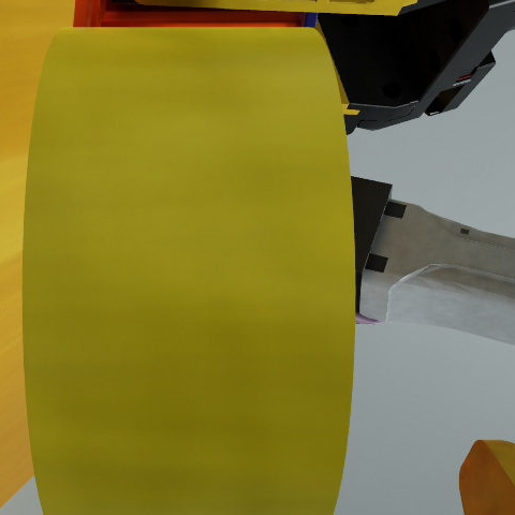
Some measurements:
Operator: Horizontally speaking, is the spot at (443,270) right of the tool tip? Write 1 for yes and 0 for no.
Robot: 1
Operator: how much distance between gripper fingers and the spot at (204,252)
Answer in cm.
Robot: The spot at (204,252) is 4.2 centimeters away.
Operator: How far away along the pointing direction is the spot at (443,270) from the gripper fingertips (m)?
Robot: Approx. 0.213 meters.
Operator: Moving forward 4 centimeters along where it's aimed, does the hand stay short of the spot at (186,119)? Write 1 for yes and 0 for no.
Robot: 0
